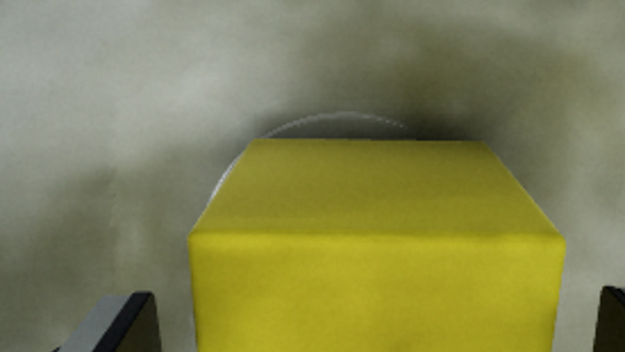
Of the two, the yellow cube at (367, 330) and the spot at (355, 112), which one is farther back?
The spot at (355, 112).

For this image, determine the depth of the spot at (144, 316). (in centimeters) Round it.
8 centimeters.

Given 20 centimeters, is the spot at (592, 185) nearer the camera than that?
Yes.

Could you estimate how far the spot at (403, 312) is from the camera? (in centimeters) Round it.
8 centimeters.

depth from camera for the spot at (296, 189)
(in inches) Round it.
4 inches.

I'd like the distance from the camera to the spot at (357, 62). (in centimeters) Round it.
11 centimeters.

